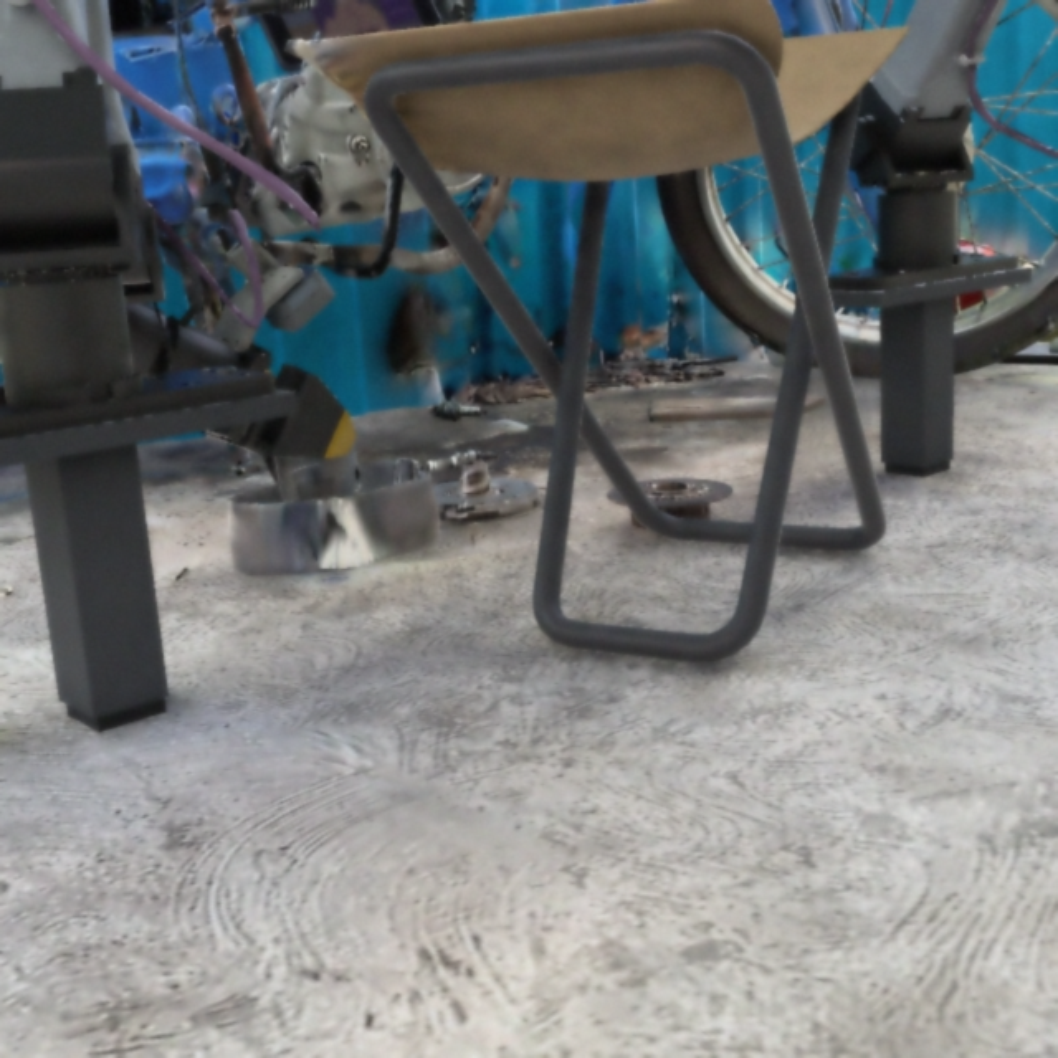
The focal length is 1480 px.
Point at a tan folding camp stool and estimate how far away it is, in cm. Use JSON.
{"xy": [643, 78], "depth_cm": 72.8}
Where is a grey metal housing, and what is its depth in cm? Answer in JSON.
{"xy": [351, 523], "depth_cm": 102.0}
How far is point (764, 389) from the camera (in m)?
1.650
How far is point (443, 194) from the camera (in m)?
0.827
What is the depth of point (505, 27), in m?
0.724
